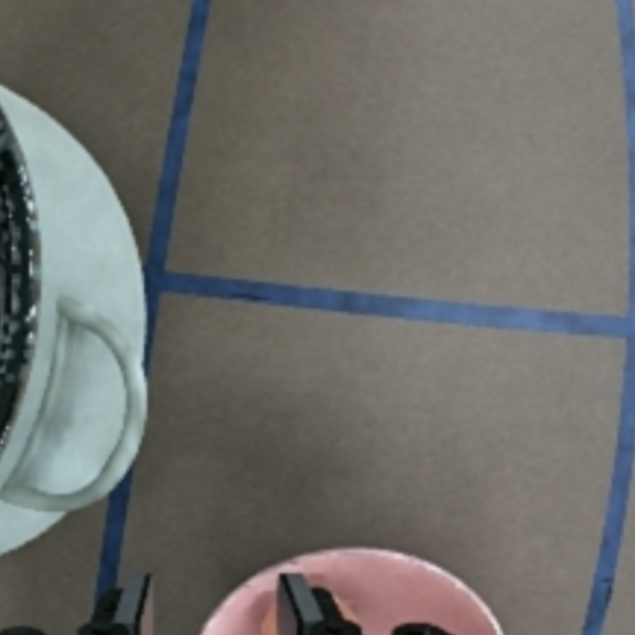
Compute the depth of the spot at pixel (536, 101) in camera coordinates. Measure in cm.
roughly 33.6 centimetres
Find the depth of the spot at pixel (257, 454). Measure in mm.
roughly 327 millimetres
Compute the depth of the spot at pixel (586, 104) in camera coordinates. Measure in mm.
roughly 334 millimetres
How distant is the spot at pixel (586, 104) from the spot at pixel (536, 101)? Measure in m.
roughly 0.028 metres
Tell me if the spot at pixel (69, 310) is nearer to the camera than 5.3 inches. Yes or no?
no
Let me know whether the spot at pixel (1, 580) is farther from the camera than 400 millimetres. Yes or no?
no
